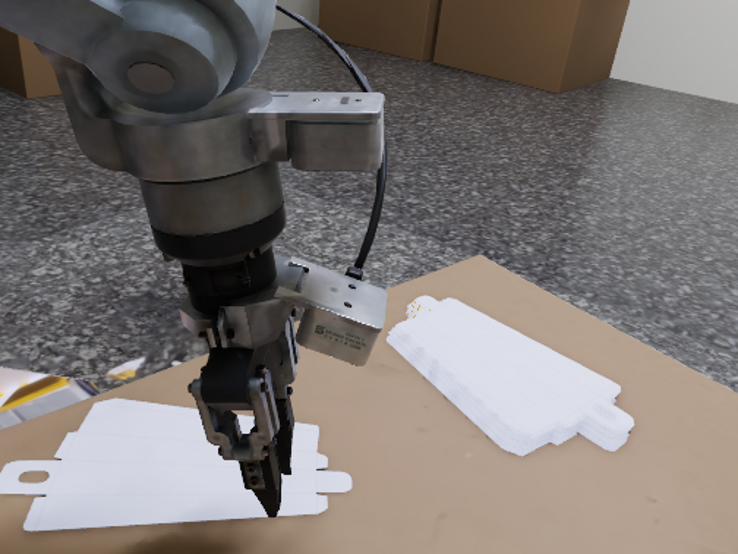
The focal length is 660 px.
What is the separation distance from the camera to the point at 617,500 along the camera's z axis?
536mm

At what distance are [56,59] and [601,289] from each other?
3.634 ft

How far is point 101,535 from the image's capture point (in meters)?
0.460

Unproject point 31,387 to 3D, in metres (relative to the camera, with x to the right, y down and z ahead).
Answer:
(-0.323, 0.106, 0.632)

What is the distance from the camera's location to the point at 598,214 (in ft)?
5.157

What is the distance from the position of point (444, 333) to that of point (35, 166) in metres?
1.235

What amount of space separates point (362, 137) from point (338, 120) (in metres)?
0.013

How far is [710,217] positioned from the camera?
63.86 inches

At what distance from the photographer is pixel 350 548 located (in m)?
0.472

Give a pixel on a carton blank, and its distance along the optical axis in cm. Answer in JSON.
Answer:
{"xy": [120, 455], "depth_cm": 52.2}

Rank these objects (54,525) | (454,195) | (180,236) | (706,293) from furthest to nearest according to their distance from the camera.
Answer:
(454,195) → (706,293) → (54,525) → (180,236)

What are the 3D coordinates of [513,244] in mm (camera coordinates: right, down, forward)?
(299, -69, 1382)

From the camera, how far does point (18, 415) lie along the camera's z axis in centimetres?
59.8

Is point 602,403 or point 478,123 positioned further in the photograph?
point 478,123

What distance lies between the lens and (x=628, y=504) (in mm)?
533

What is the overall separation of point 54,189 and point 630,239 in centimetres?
125.5

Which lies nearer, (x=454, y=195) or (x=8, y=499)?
(x=8, y=499)

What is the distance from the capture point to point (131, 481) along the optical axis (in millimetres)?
501
